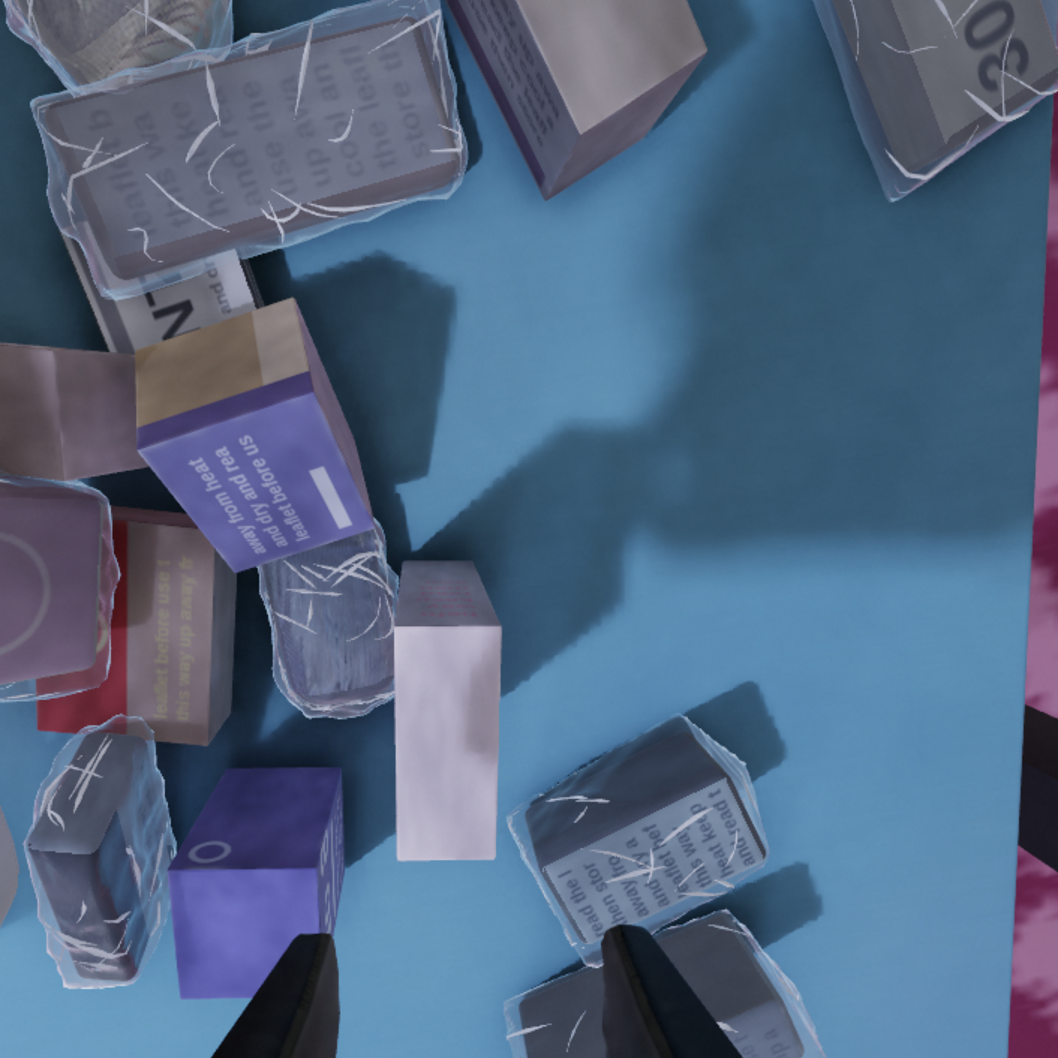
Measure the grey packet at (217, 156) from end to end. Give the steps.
Real span ~ 8.8 cm
Opposite edges: (51, 207), (456, 84)
Apparent span = sqrt((456 - 51)**2 + (207 - 84)**2) = 423 px
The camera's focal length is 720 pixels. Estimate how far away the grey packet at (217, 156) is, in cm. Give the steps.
Distance from the camera = focal length * real span / apparent span = 720 * 8.8 / 423 = 15.0 cm
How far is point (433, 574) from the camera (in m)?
0.175
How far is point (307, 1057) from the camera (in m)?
0.077
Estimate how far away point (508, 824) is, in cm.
20.8
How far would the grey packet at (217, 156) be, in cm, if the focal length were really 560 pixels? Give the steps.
Distance from the camera = focal length * real span / apparent span = 560 * 8.8 / 423 = 11.7 cm
